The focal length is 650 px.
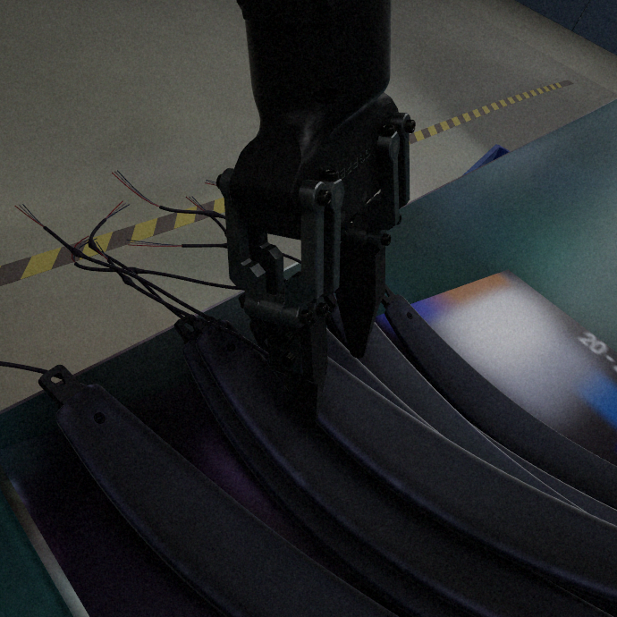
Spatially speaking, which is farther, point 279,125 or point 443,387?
point 443,387

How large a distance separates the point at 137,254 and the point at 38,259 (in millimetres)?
239

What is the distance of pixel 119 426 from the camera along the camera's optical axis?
273 mm

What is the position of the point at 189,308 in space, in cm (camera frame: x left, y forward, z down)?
(5.9, 32.4, 0.0)

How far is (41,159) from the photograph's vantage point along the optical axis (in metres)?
1.801

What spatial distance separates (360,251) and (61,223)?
1491 millimetres

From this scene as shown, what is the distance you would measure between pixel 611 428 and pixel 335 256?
312 millimetres

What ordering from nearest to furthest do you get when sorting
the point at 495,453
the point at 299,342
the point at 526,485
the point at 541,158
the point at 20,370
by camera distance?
the point at 299,342 < the point at 526,485 < the point at 495,453 < the point at 541,158 < the point at 20,370

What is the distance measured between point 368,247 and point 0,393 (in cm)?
109.8

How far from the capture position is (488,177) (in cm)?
74.0

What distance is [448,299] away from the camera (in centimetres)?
50.1

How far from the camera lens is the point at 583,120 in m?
1.100

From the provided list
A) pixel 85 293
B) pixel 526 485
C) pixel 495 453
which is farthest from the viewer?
pixel 85 293

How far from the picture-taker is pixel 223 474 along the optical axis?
307 mm

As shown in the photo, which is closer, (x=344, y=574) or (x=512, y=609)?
(x=512, y=609)

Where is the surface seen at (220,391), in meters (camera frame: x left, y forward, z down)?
(0.042, 0.311, 0.040)

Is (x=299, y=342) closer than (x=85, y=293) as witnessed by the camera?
Yes

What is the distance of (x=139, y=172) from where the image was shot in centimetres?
193.1

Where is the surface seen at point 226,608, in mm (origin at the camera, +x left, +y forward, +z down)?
(32, 251, 116)

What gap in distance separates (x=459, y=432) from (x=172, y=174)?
1.777m

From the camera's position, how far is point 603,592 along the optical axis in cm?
26.3

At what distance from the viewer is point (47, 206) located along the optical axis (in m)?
1.658

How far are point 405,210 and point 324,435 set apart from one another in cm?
33.8
